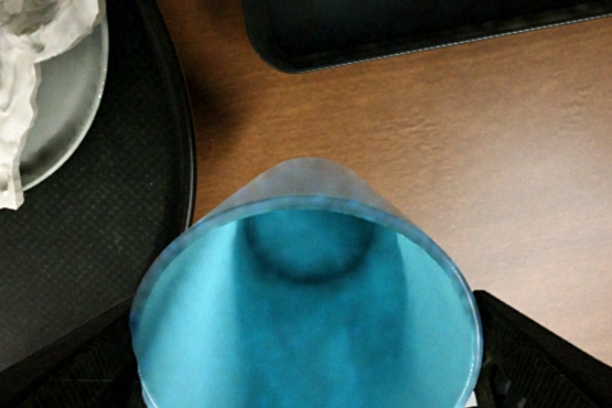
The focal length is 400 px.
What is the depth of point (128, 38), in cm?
20.9
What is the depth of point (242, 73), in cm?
22.2
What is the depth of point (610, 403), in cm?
5.1
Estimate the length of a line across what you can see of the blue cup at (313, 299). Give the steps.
Actual size ≈ 6.9 cm
Opposite edges: (133, 299), (474, 299)
Apparent size = 474 − 133 = 341 px
